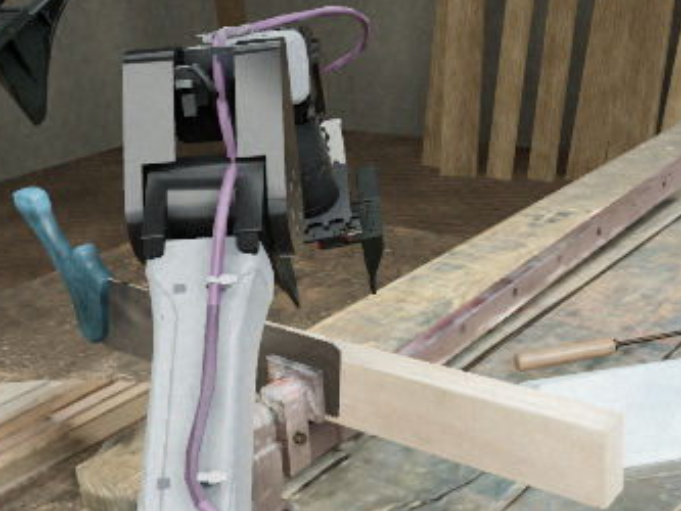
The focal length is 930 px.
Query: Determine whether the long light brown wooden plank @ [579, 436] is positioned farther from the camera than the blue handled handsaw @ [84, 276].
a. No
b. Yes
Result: a
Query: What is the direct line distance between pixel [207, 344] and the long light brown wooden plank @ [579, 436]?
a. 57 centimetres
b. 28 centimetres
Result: b
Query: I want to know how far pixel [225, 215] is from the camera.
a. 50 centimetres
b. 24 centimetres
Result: a
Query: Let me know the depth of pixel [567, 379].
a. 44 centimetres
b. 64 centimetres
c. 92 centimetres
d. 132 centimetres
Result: c
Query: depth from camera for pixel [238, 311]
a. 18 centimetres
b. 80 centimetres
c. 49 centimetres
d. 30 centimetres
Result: c
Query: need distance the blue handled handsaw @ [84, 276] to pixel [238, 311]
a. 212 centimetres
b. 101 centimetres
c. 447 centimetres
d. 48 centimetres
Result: d
